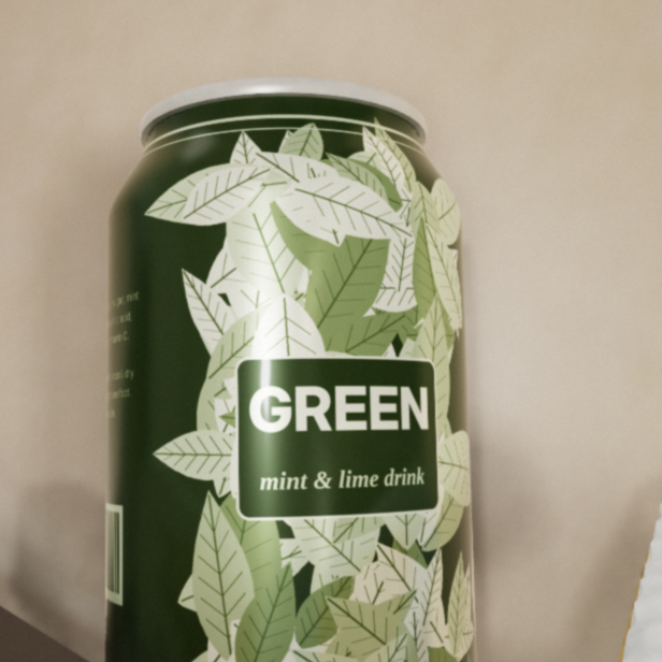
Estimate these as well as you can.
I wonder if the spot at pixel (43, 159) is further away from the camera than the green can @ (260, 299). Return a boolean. True
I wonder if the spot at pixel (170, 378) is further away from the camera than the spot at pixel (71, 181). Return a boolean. False
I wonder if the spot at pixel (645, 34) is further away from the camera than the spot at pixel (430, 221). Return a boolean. True
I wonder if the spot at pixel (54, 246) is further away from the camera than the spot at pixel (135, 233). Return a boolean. True
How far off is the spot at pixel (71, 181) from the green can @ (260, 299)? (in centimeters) 9.8
